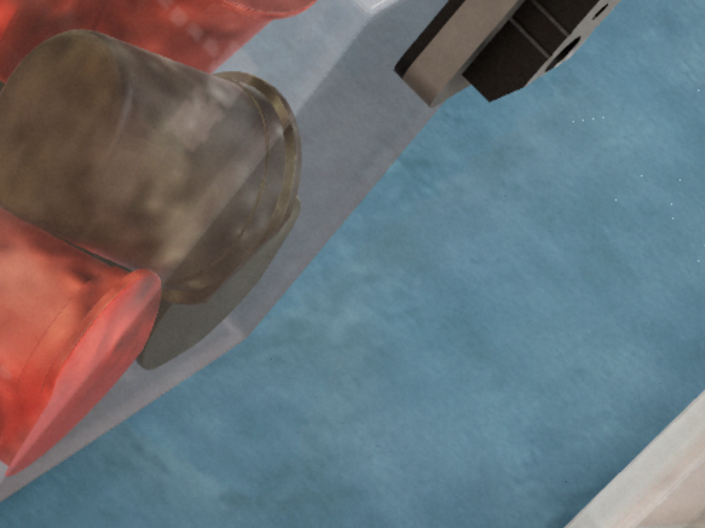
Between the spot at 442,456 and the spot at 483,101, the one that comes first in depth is the spot at 442,456.
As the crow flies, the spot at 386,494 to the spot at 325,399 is 2.1 cm.
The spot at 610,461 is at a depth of 60.0 cm.
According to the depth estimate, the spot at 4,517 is 49.7 cm from the camera.
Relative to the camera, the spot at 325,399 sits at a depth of 56.3 cm.
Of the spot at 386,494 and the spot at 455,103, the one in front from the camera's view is the spot at 386,494.
